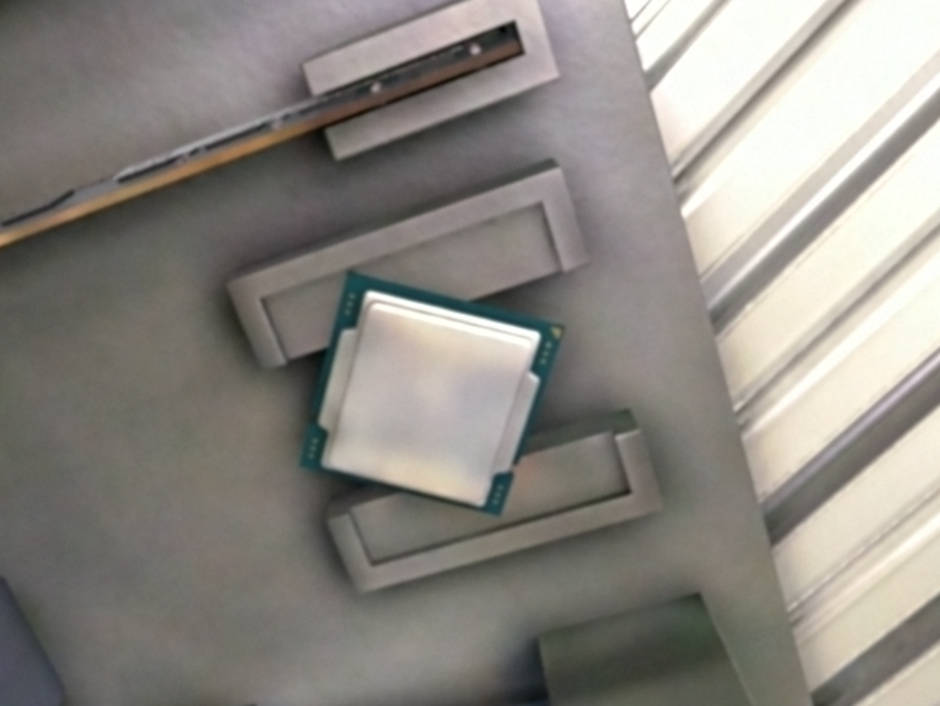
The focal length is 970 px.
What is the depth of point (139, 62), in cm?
16.0
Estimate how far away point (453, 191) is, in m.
0.163
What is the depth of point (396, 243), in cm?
15.7
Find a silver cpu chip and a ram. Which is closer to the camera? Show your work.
Silver cpu chip: pixel (397, 378), depth: about 16.3 cm
Ram: pixel (232, 146), depth: about 13.5 cm
Comparison: 13.5 < 16.3
Closer: ram
